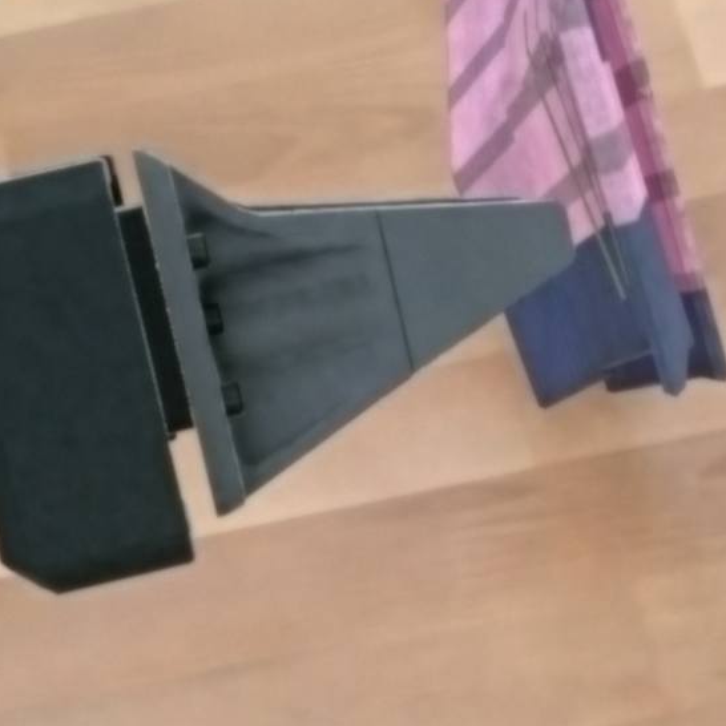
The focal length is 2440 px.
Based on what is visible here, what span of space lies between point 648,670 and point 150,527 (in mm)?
366

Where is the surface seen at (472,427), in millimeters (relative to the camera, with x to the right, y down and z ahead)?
(33, 19, 737)

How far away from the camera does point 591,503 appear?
718mm

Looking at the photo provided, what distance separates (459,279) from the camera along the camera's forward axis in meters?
0.408

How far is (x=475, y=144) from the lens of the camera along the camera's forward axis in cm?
68.6

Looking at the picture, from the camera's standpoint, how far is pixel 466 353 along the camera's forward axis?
753 mm

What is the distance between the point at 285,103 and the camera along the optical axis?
817 mm

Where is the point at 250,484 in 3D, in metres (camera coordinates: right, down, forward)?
(-0.018, 0.020, 0.392)

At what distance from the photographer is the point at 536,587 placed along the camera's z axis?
70.5cm

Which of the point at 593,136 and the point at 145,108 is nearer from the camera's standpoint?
the point at 593,136

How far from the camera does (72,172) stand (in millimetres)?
342

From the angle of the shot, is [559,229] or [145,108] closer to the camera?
[559,229]

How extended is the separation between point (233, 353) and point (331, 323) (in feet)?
0.056

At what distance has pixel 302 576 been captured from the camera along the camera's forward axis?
714mm

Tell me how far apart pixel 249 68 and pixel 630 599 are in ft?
0.788

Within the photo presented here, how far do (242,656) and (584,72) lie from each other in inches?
12.38
